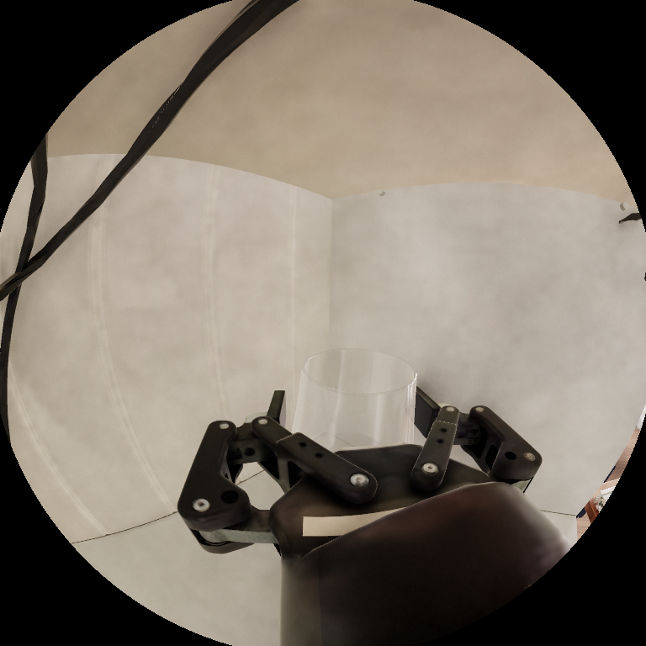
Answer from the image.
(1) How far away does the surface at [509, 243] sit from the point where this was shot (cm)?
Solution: approx. 10 centimetres
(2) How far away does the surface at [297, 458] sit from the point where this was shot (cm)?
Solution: approx. 7 centimetres
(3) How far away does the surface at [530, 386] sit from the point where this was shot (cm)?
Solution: approx. 10 centimetres
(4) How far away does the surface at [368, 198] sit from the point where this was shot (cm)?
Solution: approx. 16 centimetres
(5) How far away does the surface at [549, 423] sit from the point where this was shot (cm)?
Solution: approx. 9 centimetres
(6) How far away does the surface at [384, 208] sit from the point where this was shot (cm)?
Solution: approx. 16 centimetres
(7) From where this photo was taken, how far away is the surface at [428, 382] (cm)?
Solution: approx. 15 centimetres
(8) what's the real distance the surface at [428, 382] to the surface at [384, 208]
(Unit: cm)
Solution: approx. 13 centimetres
